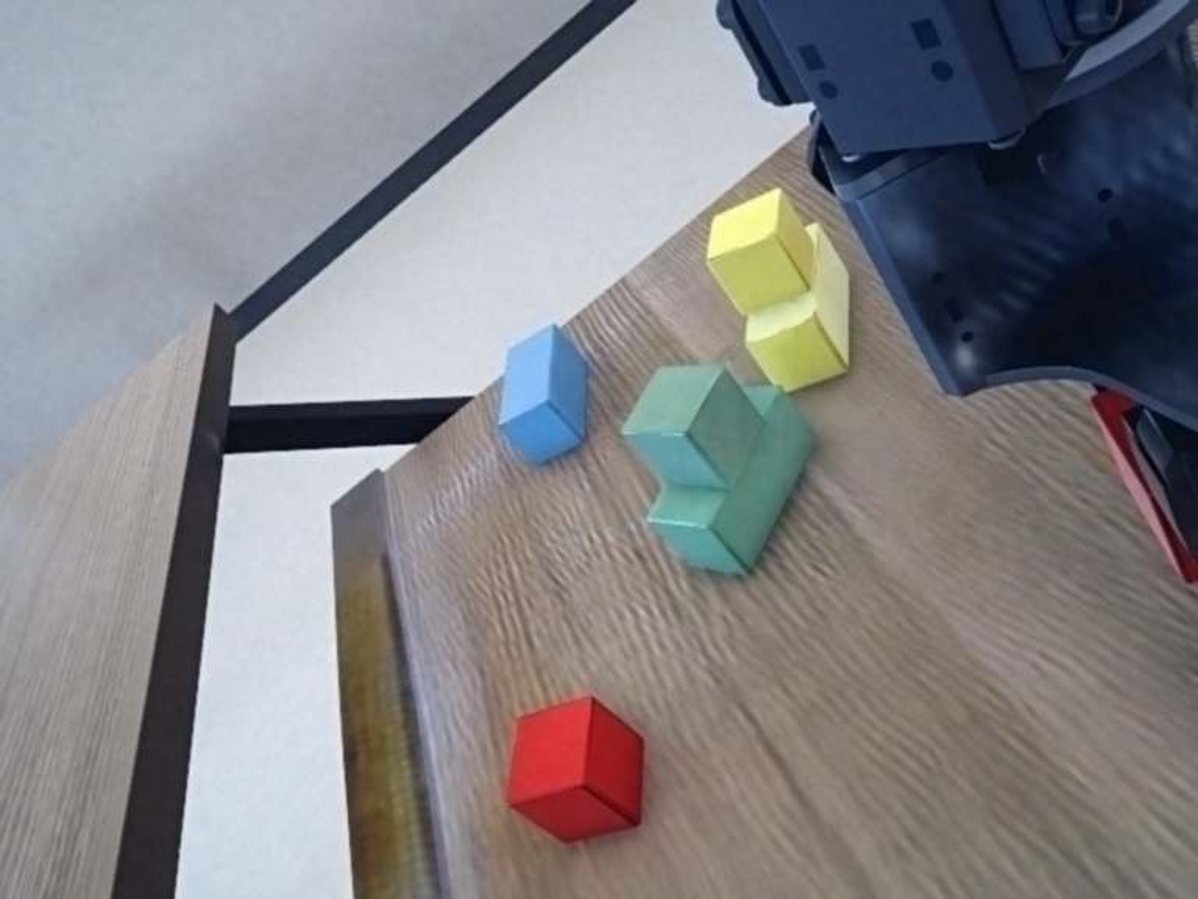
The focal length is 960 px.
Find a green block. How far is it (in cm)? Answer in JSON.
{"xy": [694, 429], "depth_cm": 29.8}
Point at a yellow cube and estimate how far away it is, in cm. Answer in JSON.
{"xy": [769, 234], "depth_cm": 34.0}
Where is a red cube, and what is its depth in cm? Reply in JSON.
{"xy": [599, 782], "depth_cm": 27.5}
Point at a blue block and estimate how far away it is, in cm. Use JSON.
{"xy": [543, 401], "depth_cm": 42.0}
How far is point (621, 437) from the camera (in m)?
0.420
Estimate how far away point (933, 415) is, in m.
0.321
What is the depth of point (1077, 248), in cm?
13.8
